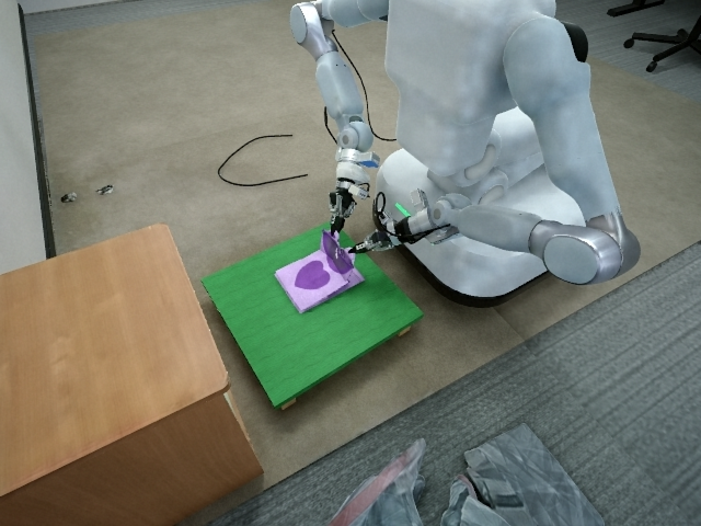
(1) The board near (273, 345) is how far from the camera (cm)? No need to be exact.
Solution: 104 cm
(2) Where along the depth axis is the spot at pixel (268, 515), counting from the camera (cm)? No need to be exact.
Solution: 88 cm
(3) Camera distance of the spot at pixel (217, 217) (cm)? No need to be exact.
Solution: 149 cm
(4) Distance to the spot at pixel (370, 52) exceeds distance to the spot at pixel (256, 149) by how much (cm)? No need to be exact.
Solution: 74 cm
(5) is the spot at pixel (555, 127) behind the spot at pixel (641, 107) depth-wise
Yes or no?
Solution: no
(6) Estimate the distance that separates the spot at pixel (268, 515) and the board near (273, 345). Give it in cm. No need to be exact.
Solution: 37 cm
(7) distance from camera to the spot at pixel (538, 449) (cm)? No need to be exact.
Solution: 96 cm
